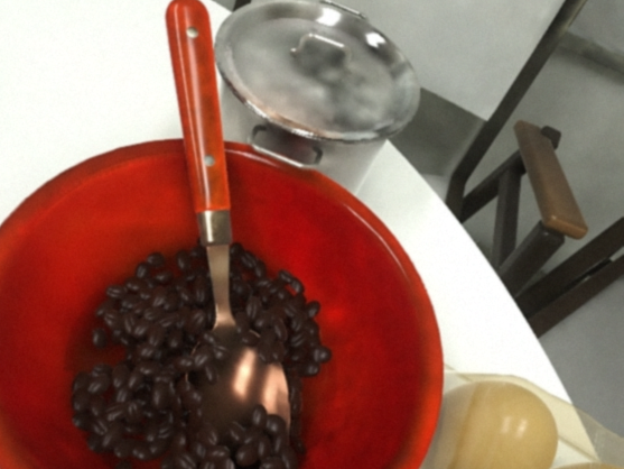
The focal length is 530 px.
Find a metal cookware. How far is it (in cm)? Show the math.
Pixel: (374, 82)
Endpoints: (222, 22), (412, 117)
Apparent size = sqrt((412 - 222)**2 + (117 - 22)**2) = 212 px
Real size ~ 9.9 cm
Depth = focal length * real size / apparent size = 530 * 9.9 / 212 = 24.8 cm
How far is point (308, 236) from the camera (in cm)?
23.7
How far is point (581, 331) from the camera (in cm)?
70.2
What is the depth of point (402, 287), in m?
0.209
